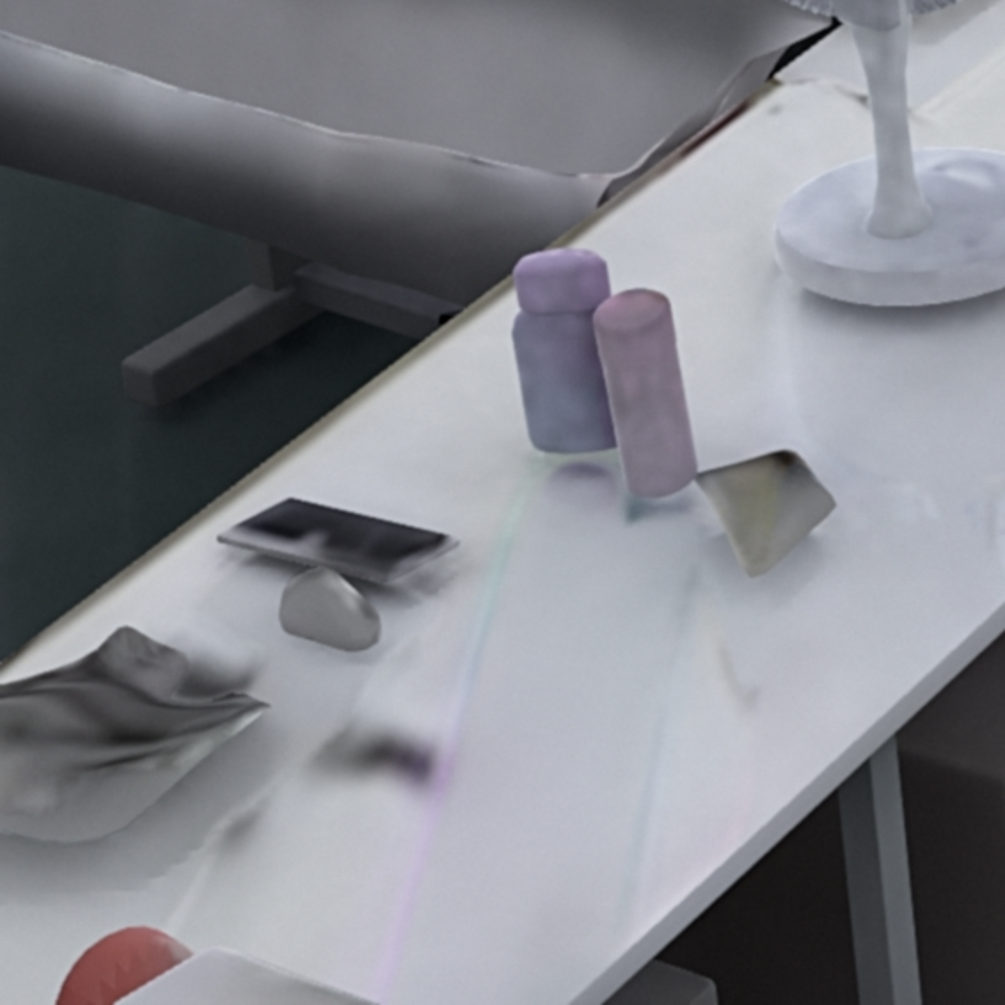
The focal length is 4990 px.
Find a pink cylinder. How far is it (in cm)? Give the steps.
Location: (650, 473)
Opposite edges: (627, 289), (666, 497)
Size in pixels = sqrt((666 - 627)^2 + (497 - 289)^2) = 212 px
True size: about 15.7 cm
Distance from the camera = focal length * true size / size in pixels = 4990 * 15.7 / 212 = 369.5 cm
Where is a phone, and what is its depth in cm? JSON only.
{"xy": [340, 544], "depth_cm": 362.0}
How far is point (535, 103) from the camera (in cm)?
453.5
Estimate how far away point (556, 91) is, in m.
4.523
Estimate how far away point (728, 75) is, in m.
4.414
